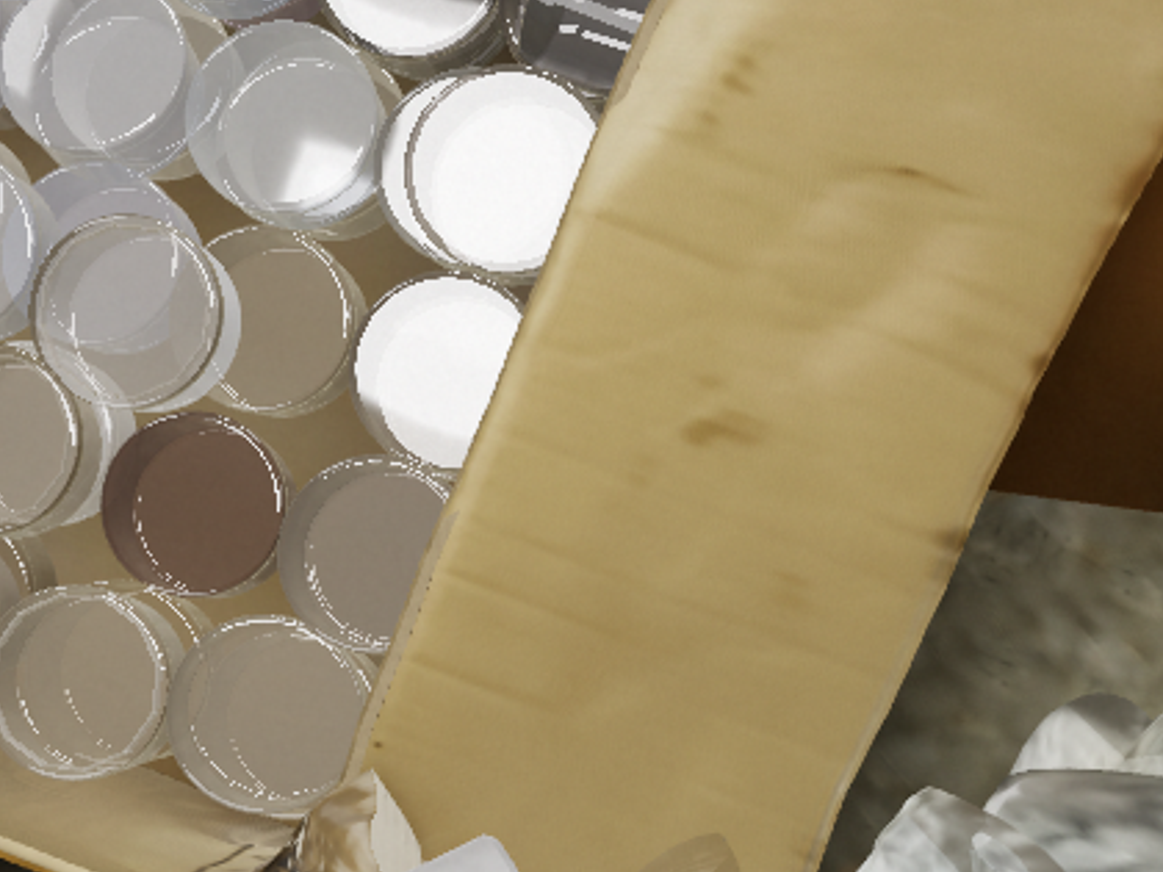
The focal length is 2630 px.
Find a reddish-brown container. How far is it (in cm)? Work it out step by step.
Location: (195, 513)
Edge pixels: (172, 594), (218, 415)
Size in pixels = sqrt((218 - 172)^2 + (594 - 415)^2) = 185 px
Physical size ≈ 9.3 cm
Distance = focal length * physical size / size in pixels = 2630 * 9.3 / 185 = 132.2 cm
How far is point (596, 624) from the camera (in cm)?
110.9
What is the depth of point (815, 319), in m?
1.120
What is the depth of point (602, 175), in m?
1.096
